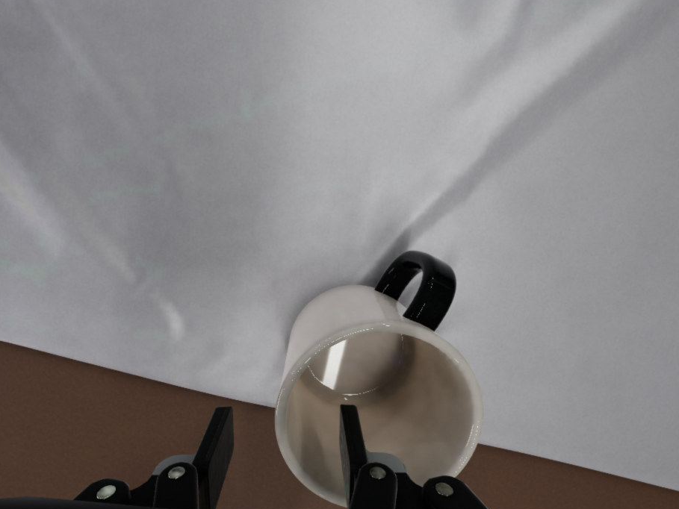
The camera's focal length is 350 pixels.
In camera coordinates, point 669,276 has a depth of 26.2 centimeters.
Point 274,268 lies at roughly 22.9 centimeters from the camera.
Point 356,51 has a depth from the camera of 21.7 centimeters.
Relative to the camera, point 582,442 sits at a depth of 27.1 centimeters.
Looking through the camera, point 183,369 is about 22.8 centimeters away.
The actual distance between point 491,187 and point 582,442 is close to 20.5 centimeters.
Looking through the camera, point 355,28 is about 21.5 centimeters away.
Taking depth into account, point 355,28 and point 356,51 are 1.2 centimeters apart.
